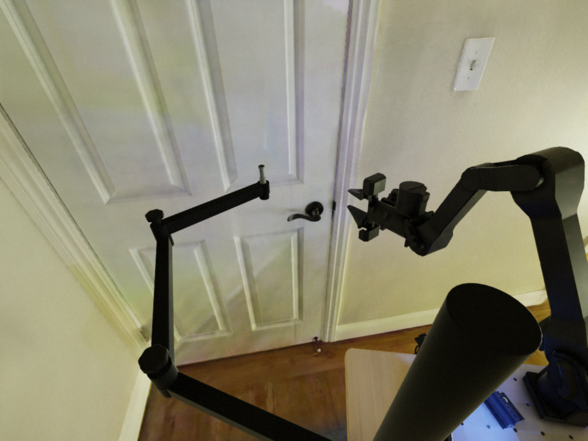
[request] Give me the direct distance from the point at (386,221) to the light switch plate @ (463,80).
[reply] approximately 48.1 cm
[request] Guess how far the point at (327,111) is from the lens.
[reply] approximately 73.8 cm
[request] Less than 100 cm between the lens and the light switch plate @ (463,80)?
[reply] yes
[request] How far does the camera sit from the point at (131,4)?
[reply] approximately 54.9 cm
